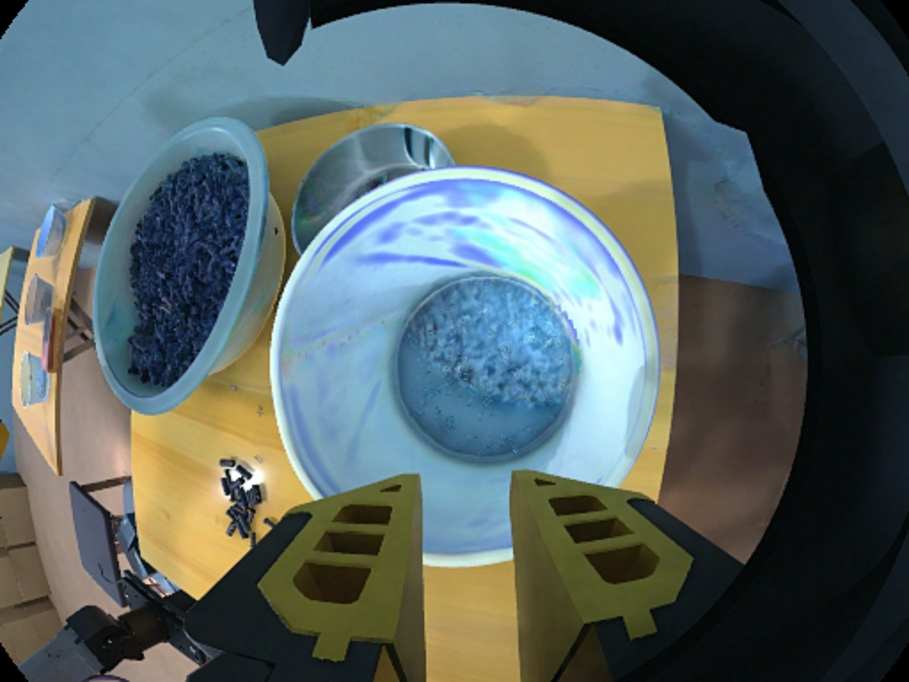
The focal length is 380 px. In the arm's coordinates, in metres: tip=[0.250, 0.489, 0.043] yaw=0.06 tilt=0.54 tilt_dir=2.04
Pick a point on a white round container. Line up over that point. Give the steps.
White round container: pixel (366, 274)
Going straight down, the gripper lands at: (508, 424)
Offset right in the image ≈ -0.070 m
Offset up in the image ≈ 0.086 m
Image right, in the arm's axes = (cos(yaw), sin(yaw)) = (cos(0.06), sin(0.06)) = (0.998, 0.060)
Image up, in the arm's axes = (-sin(yaw), cos(yaw)) = (-0.060, 0.998)
Move = offset right × image right + offset up × image up = -0.070 × (0.998, 0.060) + 0.086 × (-0.060, 0.998) = (-0.075, 0.082) m
Goal = tip + move = (0.250, 0.489) + (-0.075, 0.082) = (0.175, 0.571) m
Distance to move = √((-0.075)² + 0.082²) = 0.111 m
Already lined up (within 0.02 m)? 0.111 ≥ 0.02, so no
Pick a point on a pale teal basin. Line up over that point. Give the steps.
Pale teal basin: pixel (141, 398)
Going straight down, the gripper lands at: (508, 424)
Offset right in the image ≈ -0.303 m
Offset up in the image ≈ 0.010 m
Image right, in the arm's axes = (cos(yaw), sin(yaw)) = (cos(0.06), sin(0.06)) = (0.998, 0.060)
Image up, in the arm's axes = (-sin(yaw), cos(yaw)) = (-0.060, 0.998)
Move = offset right × image right + offset up × image up = -0.303 × (0.998, 0.060) + 0.010 × (-0.060, 0.998) = (-0.303, -0.008) m
Goal = tip + move = (0.250, 0.489) + (-0.303, -0.008) = (-0.053, 0.481) m
Distance to move = √((-0.303)² + (-0.008)²) = 0.303 m
Already lined up (within 0.02 m)? 0.303 ≥ 0.02, so no
